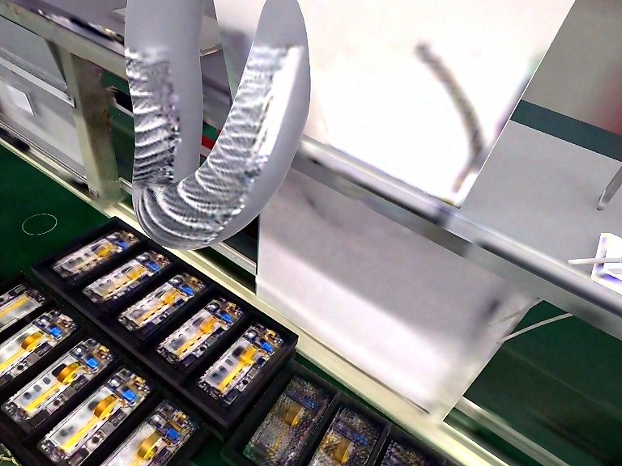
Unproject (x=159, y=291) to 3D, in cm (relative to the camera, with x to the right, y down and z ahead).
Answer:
(-28.9, 11.2, 78.8)

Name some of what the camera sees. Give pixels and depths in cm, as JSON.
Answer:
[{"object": "black tray", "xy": [142, 349], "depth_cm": 68.6}, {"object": "phone board", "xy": [357, 446], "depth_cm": 65.4}]

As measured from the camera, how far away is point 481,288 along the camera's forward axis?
19.83 inches

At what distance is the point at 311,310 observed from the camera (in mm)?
755

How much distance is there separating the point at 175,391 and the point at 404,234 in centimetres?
44.6

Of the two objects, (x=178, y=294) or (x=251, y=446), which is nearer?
(x=251, y=446)

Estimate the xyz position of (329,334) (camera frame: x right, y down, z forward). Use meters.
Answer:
(0.034, 0.187, 0.763)

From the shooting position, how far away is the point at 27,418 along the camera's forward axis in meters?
0.621

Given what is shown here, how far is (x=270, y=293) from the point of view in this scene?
31.79 inches

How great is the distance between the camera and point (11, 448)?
1.904ft

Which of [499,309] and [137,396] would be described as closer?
[499,309]

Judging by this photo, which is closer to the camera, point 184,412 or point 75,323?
point 184,412

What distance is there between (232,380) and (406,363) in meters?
0.286

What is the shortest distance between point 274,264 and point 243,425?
267mm

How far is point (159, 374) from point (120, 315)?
0.456 feet

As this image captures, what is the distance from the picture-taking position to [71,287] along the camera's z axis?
2.478ft

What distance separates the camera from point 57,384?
0.664 metres

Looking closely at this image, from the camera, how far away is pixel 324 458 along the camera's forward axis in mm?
636
